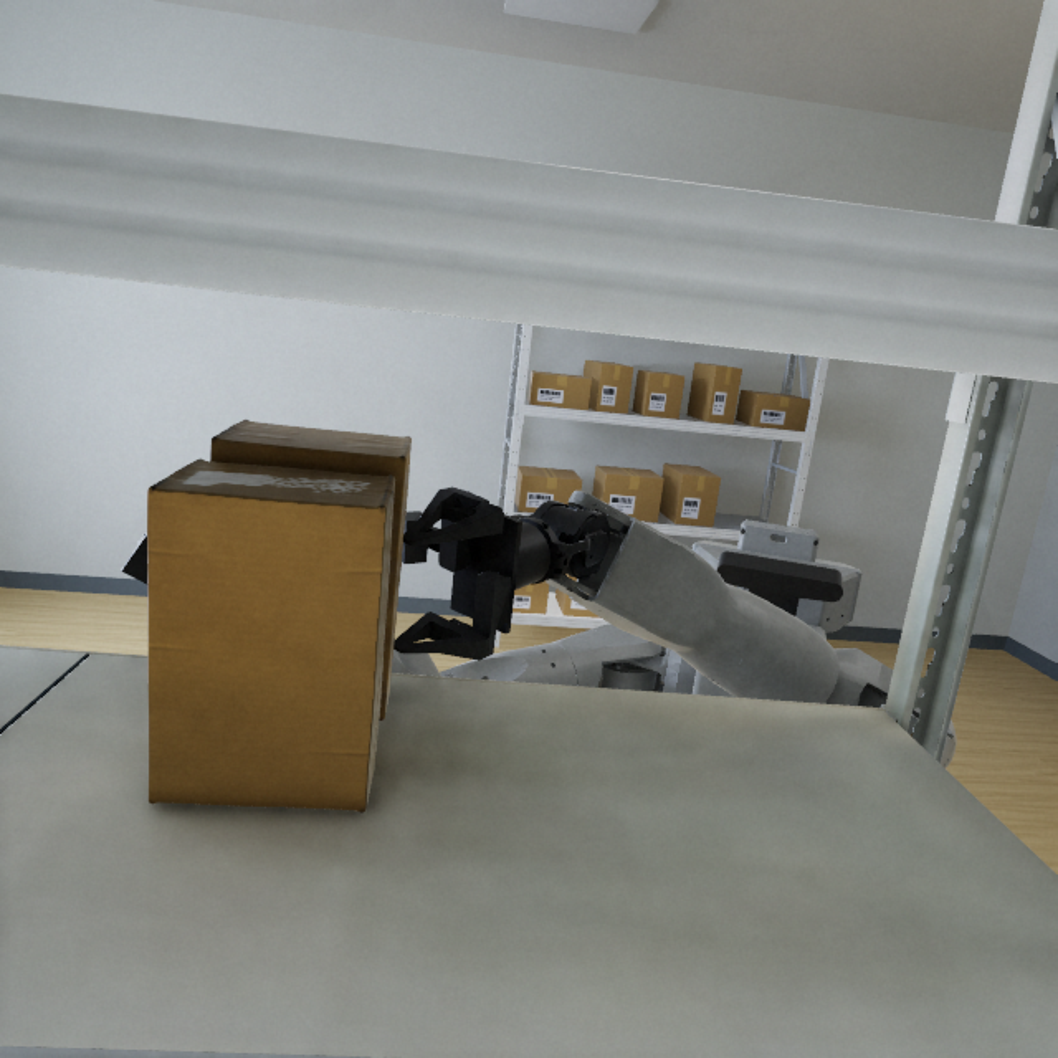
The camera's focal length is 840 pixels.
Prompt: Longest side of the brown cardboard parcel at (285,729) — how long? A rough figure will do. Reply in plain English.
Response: A ruler laid along the brown cardboard parcel at (285,729) would read about 21 cm.

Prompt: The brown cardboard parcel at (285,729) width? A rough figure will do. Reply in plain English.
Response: The true width of the brown cardboard parcel at (285,729) is 13 cm.

